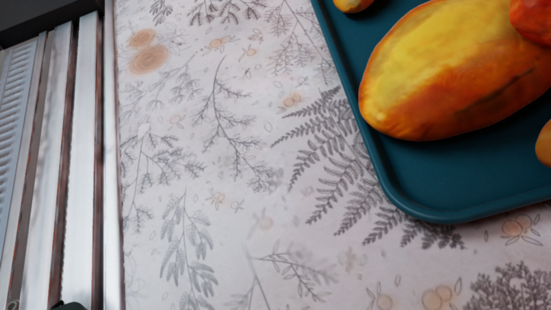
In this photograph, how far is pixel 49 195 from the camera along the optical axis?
1.253 feet

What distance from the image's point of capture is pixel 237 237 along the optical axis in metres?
0.316

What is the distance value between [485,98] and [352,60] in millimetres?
126

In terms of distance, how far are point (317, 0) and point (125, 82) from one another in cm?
18.6

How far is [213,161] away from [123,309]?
0.383ft

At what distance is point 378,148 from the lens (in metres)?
0.313

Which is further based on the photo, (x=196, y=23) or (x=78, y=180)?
(x=196, y=23)

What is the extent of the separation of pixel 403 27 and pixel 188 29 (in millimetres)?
232

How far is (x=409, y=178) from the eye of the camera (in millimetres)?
305

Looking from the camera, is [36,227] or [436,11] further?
[36,227]

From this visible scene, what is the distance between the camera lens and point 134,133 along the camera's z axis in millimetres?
408

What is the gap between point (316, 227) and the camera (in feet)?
0.999

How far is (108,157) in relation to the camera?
0.391 meters

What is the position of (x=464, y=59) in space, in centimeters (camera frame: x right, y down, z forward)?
(10.9, -5.5, 29.3)

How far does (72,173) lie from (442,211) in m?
0.274

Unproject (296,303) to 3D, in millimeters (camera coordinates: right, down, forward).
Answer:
(11, 81, 277)

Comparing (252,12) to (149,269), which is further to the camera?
(252,12)

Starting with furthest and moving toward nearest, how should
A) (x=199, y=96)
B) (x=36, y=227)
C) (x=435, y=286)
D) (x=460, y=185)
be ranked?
(x=199, y=96), (x=36, y=227), (x=460, y=185), (x=435, y=286)

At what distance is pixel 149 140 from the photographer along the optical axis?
0.398m

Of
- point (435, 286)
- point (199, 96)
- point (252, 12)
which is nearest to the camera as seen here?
point (435, 286)

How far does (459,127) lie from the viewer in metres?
0.293

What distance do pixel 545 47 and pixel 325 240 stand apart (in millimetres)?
170

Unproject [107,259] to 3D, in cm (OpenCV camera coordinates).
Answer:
(-10.9, 6.8, 32.7)
